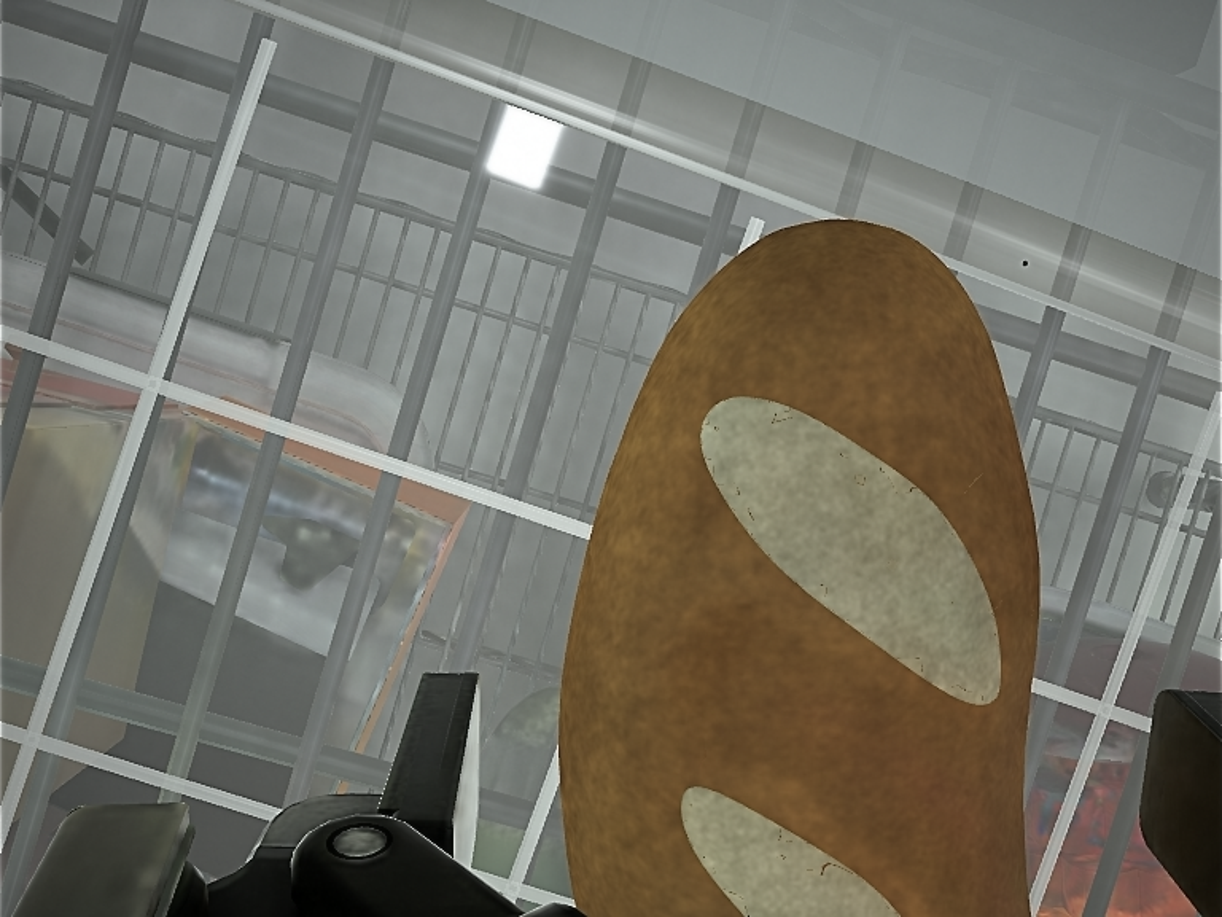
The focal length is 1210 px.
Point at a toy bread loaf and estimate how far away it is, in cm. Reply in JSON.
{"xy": [807, 620], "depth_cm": 14.4}
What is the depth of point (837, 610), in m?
0.144
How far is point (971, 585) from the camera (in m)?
0.148
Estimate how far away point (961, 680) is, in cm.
14.9
